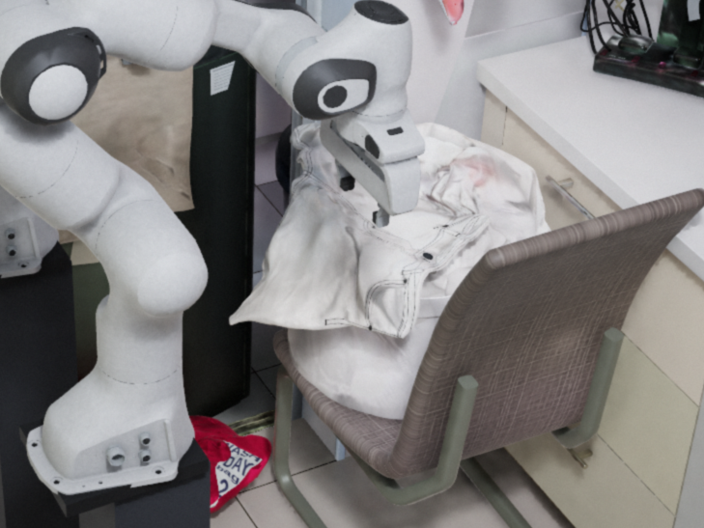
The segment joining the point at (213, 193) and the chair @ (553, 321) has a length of seventy-four centimetres.
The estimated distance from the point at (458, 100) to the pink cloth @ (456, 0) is thirty-six centimetres.
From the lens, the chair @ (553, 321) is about two hundred seventy-eight centimetres away.
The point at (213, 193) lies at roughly three hundred twenty-two centimetres from the camera.
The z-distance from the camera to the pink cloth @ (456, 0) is two hundred seventy-seven centimetres.
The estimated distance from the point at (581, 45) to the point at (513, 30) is fourteen centimetres.
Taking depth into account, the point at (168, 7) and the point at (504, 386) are one hundred four centimetres apart.
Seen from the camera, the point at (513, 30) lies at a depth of three hundred eight centimetres.
